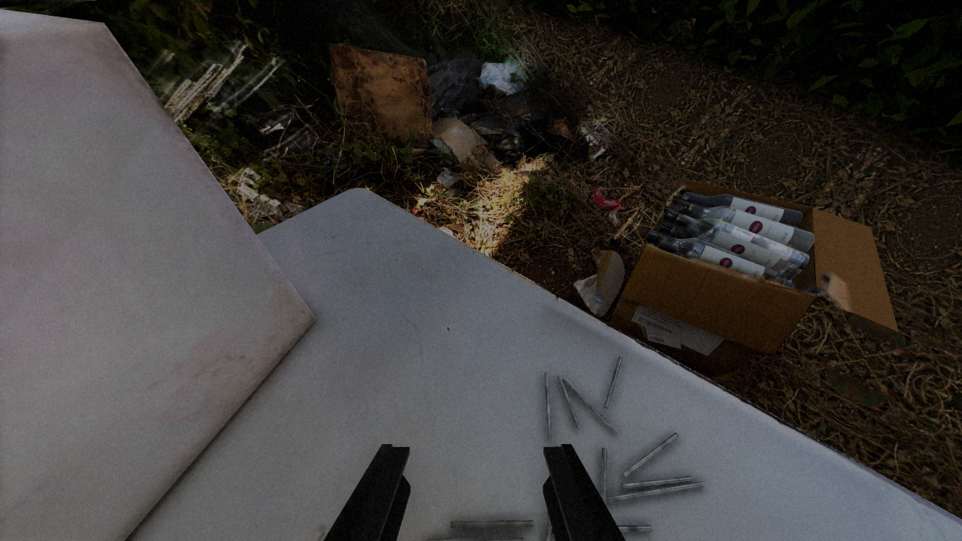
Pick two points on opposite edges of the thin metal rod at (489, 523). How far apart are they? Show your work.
Real size ≈ 4.4 cm
Opposite edges: (450, 524), (533, 523)
Size in the image = sqrt((533 - 450)^2 + (524 - 523)^2) = 83 px
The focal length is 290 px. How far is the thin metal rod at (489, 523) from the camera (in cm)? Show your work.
Distance from the camera = focal length * real size / size in the image = 290 * 4.4 / 83 = 15.4 cm
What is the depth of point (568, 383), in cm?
20.2
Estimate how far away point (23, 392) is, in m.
0.107
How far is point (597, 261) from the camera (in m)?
1.201
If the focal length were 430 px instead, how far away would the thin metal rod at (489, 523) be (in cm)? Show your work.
Distance from the camera = focal length * real size / size in the image = 430 * 4.4 / 83 = 22.8 cm
